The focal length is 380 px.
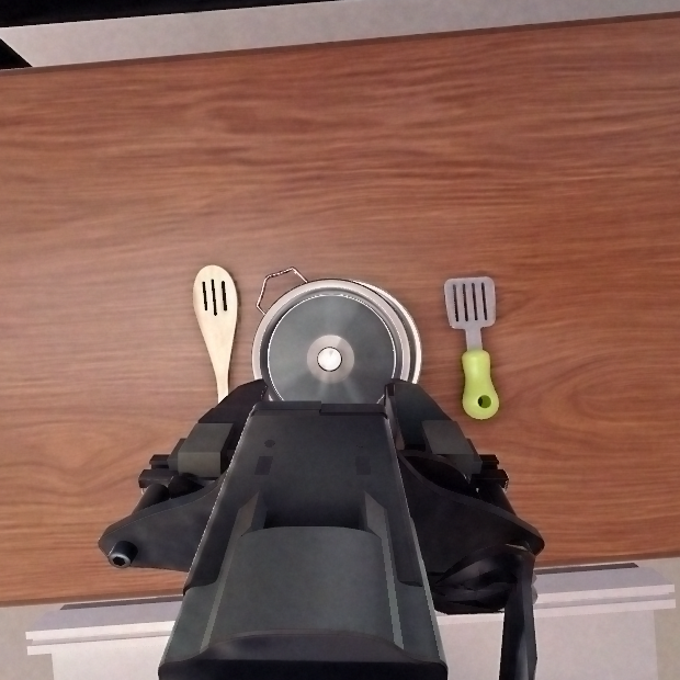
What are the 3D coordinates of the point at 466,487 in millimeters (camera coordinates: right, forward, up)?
(31, 94, -36)

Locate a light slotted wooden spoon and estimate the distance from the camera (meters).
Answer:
(223, 342), 0.274 meters

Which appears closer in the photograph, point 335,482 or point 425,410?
point 335,482

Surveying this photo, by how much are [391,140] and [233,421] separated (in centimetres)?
24.4

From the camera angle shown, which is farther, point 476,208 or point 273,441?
point 476,208

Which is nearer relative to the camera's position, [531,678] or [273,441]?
[531,678]

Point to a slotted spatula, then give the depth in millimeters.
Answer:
(474, 375), 265 millimeters

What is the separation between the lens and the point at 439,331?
279 millimetres

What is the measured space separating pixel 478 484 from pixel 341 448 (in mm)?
57

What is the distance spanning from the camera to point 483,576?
6.3 centimetres

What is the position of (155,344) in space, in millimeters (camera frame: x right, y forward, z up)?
(-135, 279, -4)

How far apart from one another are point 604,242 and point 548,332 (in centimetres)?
7.6

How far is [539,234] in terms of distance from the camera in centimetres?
27.9

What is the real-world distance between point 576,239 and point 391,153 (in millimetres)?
147

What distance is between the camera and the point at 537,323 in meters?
0.279

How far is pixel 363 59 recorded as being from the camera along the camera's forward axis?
277 mm

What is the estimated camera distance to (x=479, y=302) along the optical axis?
0.903 feet

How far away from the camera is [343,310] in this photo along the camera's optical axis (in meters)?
0.238

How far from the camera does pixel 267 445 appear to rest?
0.066 meters
